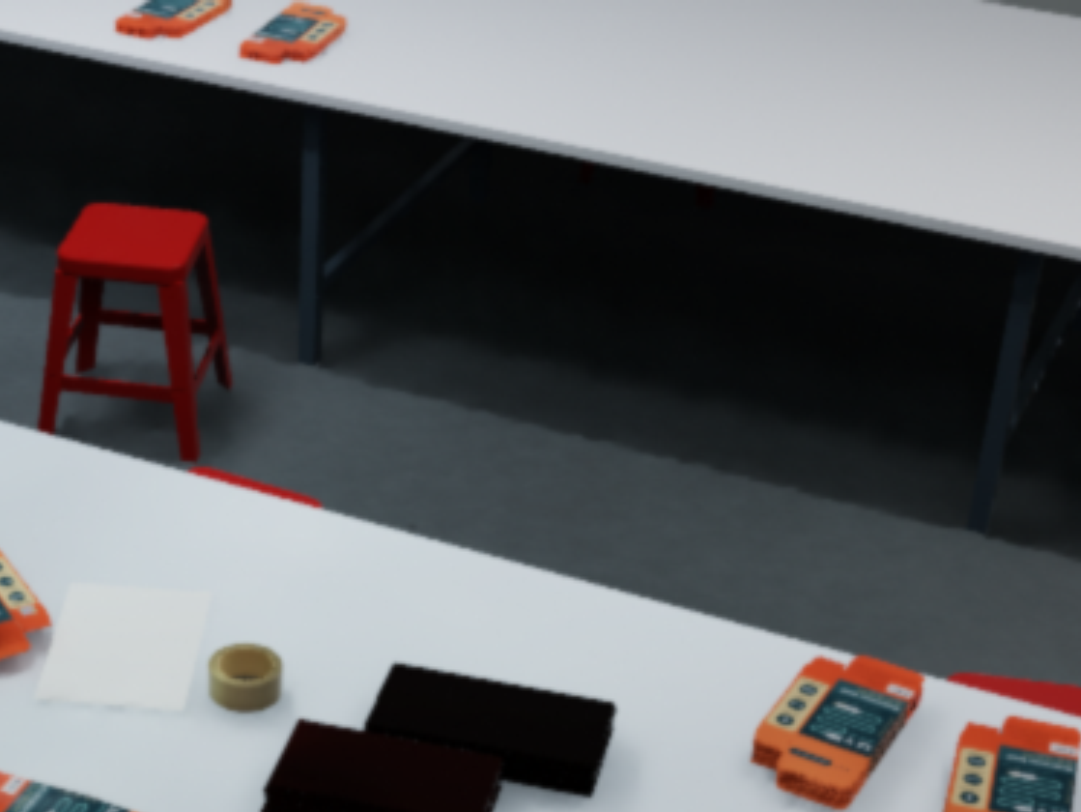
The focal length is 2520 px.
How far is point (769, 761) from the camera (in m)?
3.379
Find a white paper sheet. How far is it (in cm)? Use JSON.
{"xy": [108, 636], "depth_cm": 364.9}
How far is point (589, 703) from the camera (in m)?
3.418
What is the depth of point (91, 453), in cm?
408.7
